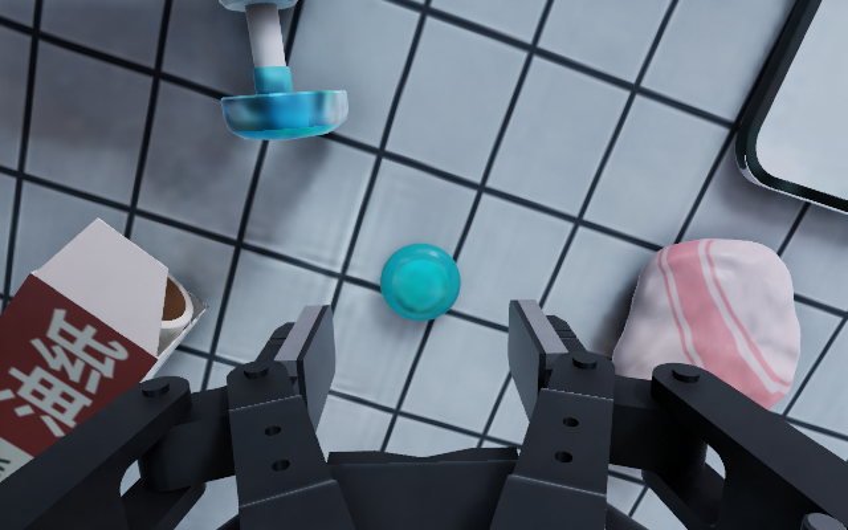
Prompt: Please work out how wide the small teal disc located at <412, 268> is. Give it in centimetres. No need to be exact. Just the number.
Response: 3

Prompt: How much distance separates the camera from the small teal disc located at <412, 268>? Give it in centimetres. No need to be exact. Just the number.
Response: 19

